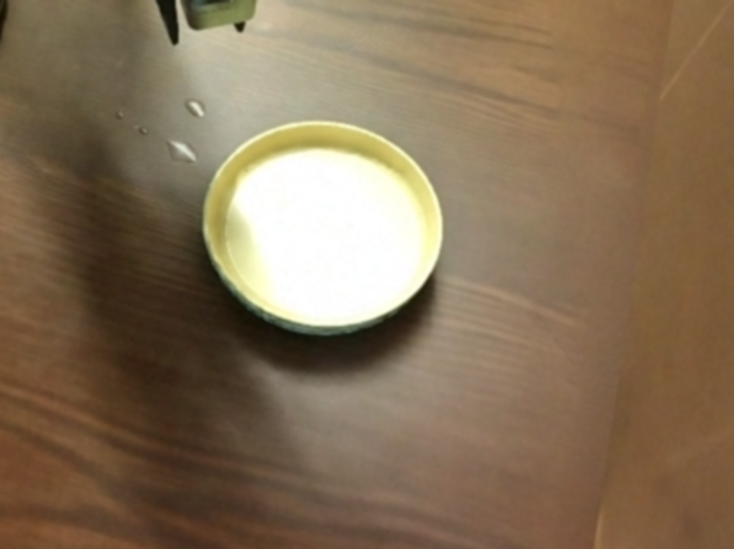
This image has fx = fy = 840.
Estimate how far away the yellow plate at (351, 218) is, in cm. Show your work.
True size ≈ 18.7 cm
Opposite edges: (204, 224), (441, 224)
Apparent size = 441 − 204 = 237 px
Depth = focal length × true size ÷ apparent size = 840 × 18.7 ÷ 237 = 66.3 cm
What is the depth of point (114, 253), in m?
0.68
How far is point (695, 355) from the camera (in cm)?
52.9
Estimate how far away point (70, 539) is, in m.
0.59
